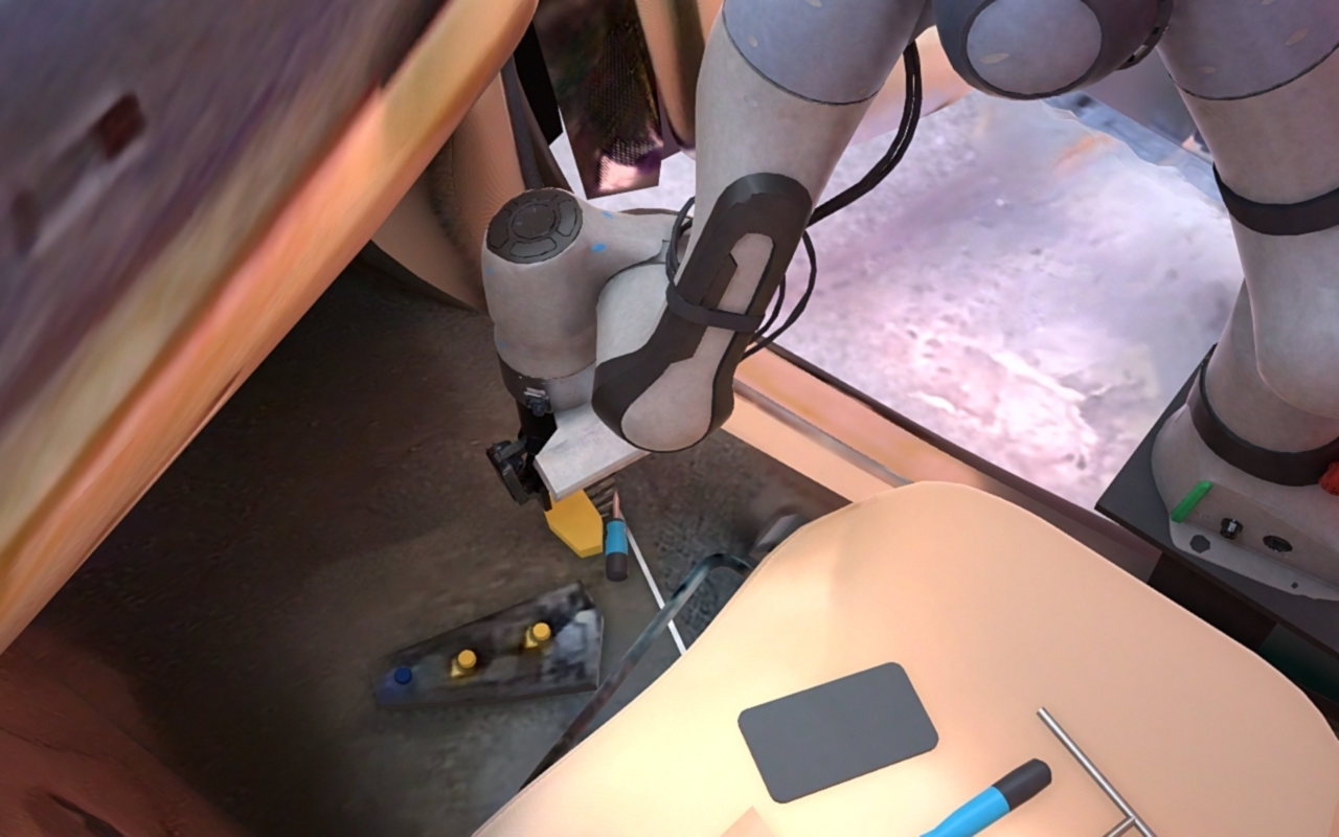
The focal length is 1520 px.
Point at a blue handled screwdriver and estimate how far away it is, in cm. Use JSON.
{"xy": [1001, 796], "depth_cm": 96.8}
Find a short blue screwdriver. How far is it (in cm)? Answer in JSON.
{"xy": [617, 557], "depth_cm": 134.7}
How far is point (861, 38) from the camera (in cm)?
85.7
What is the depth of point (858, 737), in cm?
100.2
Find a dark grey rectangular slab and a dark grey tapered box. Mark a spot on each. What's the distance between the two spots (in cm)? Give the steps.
Dark grey rectangular slab: at (809, 745), depth ≈ 99.8 cm
Dark grey tapered box: at (517, 657), depth ≈ 130.0 cm
Gap in the image plane ≈ 22.3 cm
Depth gap = 130.0 - 99.8 = 30.2 cm
Total distance = sqrt(gap in the image plane^2 + depth gap^2) = sqrt(22.3^2 + 30.2^2) = 37.5 cm
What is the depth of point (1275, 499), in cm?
116.7
